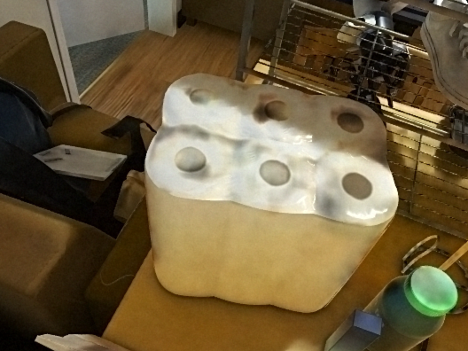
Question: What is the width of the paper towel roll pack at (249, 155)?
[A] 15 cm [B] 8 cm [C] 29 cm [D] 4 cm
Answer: C

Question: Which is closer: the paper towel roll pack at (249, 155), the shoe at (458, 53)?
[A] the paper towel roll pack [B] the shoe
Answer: A

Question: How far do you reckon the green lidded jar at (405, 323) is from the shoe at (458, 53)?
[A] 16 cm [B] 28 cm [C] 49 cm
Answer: C

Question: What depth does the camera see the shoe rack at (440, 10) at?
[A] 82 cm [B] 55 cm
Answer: B

